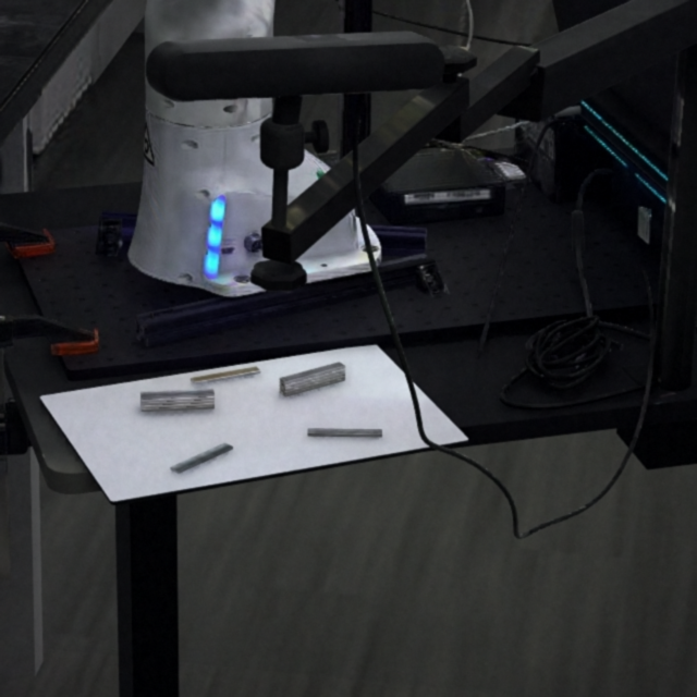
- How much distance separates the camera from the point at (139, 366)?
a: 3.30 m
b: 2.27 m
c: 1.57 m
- b
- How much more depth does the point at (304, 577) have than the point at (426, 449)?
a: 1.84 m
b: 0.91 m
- a
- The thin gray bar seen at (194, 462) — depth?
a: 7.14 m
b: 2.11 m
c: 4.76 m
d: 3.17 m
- b
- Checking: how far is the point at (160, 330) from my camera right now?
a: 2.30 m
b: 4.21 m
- a
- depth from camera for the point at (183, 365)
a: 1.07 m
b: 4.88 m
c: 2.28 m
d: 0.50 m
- c
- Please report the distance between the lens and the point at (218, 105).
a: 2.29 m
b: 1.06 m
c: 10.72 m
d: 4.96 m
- a
